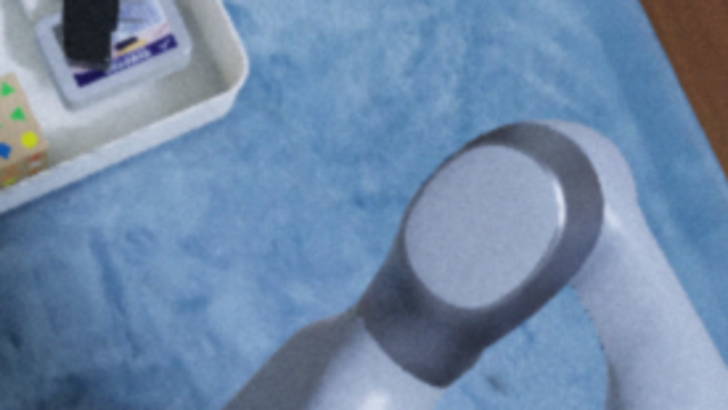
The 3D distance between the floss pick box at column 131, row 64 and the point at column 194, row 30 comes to 0.06m.
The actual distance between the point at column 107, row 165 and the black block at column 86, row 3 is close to 0.11m.
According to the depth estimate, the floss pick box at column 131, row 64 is 3.13m from the camera.
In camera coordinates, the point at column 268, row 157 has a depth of 3.16m.
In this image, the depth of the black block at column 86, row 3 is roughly 3.11m.
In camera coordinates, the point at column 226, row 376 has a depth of 3.12m.
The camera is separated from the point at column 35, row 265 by 3.13m.
